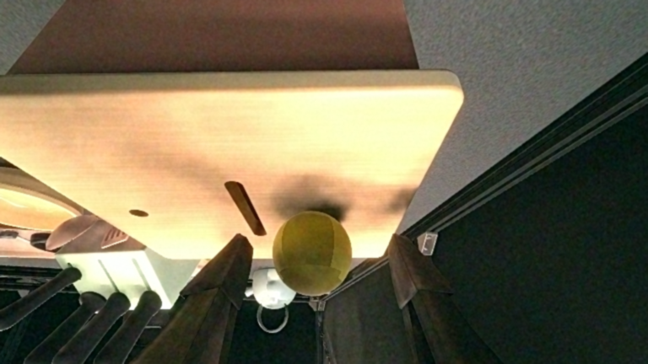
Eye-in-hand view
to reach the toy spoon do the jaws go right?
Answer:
no
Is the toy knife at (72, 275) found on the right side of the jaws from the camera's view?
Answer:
no
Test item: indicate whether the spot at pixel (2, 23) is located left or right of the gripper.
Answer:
left
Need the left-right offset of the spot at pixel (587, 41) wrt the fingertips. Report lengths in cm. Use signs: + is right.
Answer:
+16.6
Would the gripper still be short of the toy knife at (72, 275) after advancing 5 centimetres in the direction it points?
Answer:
no
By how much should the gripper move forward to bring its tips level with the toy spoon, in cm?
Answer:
6.7
